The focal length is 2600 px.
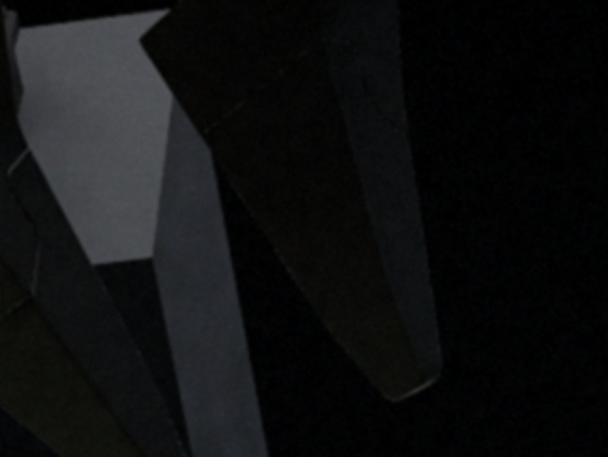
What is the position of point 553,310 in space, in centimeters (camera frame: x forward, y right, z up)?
(195.5, 18.7, -6.1)

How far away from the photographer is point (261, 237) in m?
2.122

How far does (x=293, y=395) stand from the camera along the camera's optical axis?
1906 millimetres

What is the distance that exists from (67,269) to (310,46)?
2.18 inches

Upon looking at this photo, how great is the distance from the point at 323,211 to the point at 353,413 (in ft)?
4.930

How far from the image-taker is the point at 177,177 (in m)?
0.664

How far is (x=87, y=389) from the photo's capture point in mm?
339

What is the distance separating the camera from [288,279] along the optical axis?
2.054m

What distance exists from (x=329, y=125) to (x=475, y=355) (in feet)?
5.096

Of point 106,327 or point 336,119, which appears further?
point 336,119

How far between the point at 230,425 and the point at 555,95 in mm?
1582

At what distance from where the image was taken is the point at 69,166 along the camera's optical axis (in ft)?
2.126

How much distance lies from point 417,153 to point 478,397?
391 millimetres

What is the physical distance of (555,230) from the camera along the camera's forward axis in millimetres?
2059

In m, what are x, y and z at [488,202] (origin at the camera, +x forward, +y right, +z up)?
(2.115, 0.150, 0.021)

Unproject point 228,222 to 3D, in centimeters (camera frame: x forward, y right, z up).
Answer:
(215.3, -6.2, 0.5)

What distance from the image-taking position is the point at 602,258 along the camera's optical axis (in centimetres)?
201.0

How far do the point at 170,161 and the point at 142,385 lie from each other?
0.315 meters

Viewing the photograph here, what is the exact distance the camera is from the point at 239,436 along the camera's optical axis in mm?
728
